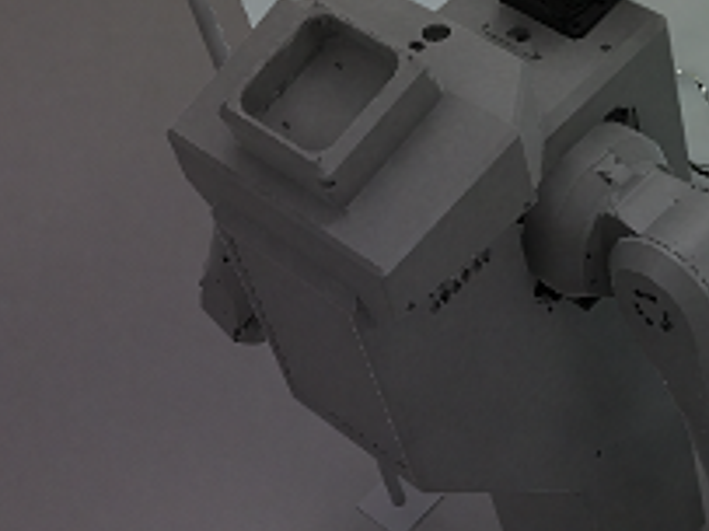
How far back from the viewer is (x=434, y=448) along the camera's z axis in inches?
66.92

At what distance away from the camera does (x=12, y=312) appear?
3513mm

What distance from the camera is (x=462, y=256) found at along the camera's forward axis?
151.3cm

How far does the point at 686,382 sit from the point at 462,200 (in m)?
0.292

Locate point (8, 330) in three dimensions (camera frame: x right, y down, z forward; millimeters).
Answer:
(-603, 111, 3489)

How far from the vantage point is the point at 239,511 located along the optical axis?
313.6 cm

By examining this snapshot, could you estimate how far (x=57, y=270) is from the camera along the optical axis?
139.79 inches

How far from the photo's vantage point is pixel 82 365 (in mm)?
3400

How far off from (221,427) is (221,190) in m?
1.686

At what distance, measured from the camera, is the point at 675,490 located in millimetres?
2093

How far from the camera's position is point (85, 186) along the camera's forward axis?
3666 millimetres

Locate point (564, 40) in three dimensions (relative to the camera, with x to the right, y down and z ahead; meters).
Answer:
(0.178, -0.192, 1.647)

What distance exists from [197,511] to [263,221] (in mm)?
1648

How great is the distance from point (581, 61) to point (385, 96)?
0.751 ft

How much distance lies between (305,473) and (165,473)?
0.236m

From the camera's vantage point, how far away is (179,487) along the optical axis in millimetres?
3193

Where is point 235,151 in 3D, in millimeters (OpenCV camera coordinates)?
(-94, -91, 1565)
